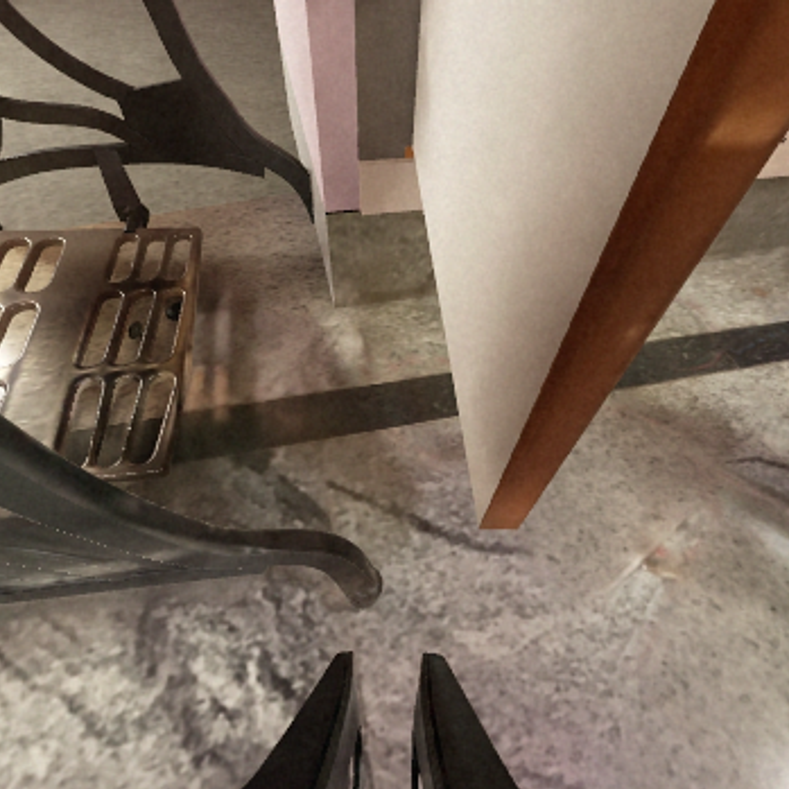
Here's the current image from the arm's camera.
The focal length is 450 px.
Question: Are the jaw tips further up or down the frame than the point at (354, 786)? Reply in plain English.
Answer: The jaw tips are further up in the frame.

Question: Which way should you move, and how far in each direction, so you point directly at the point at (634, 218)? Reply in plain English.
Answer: Move 41 mm to the right and 83 mm up to align with the point at (634, 218).

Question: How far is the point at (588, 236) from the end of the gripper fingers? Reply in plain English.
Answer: Something like 93 mm.

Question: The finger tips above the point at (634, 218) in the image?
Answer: No.

